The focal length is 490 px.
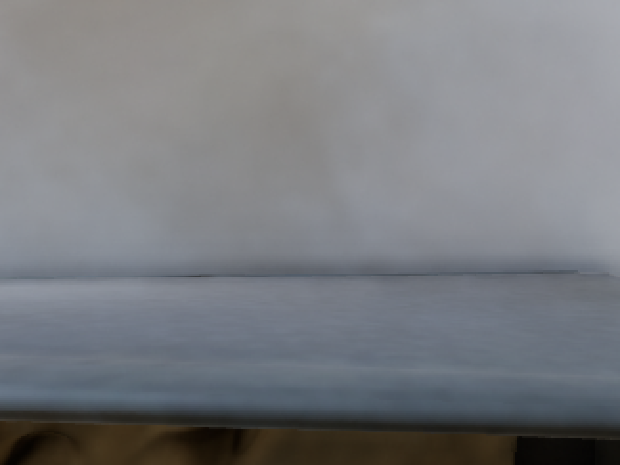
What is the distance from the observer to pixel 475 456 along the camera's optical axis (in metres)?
0.135

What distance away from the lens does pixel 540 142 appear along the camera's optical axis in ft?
0.580

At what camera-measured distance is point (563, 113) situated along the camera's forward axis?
6.86 inches

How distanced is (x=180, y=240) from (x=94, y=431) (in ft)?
0.234

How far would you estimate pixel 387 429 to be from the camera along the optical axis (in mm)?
61

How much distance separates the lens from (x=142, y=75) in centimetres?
20.0

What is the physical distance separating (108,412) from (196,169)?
14.3 centimetres

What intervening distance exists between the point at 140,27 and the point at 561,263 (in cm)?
19.0

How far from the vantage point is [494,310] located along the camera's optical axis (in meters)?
0.113

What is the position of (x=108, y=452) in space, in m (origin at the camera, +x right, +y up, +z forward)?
(-0.051, -0.056, 0.151)

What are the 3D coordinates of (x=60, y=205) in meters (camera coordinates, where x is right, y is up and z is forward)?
(-0.093, 0.013, 0.208)

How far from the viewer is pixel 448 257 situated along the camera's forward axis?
0.610ft

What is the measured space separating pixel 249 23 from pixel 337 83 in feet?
0.139

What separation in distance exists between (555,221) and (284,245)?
10.6 cm

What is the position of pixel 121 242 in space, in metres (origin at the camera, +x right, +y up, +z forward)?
(-0.069, -0.001, 0.206)

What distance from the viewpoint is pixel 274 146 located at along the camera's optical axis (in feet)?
0.635

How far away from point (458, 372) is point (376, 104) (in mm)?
138

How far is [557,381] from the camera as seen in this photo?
0.063m
